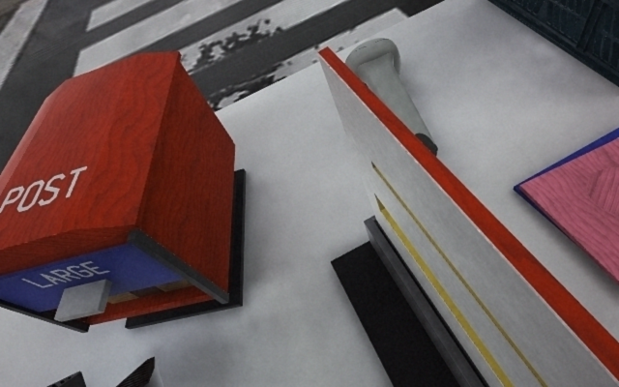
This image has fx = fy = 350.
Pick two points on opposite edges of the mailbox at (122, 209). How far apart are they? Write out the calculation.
Physical span ≈ 23.1 cm
Endpoints: (122, 59), (122, 318)
Span in the image = 318 − 59 = 259 px
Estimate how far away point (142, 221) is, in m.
0.215
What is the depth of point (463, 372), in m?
0.213
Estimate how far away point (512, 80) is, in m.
0.400
